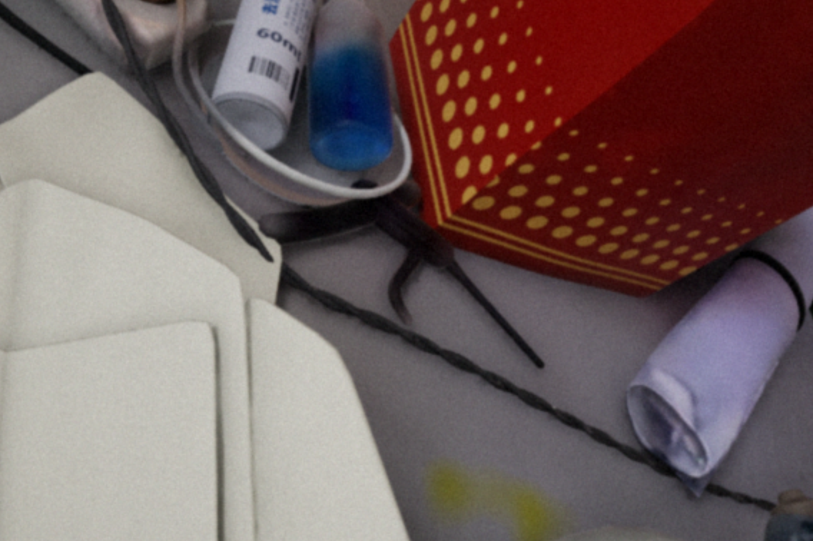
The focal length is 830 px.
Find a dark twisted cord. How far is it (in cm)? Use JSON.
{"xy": [295, 281], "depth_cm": 38.6}
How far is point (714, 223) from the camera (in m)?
0.50
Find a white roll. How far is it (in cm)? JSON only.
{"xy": [720, 388], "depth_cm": 49.5}
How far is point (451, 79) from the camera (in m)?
0.48
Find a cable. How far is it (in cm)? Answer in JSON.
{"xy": [209, 136], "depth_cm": 40.4}
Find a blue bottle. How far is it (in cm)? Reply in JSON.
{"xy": [342, 130], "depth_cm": 41.4}
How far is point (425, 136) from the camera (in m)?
0.49
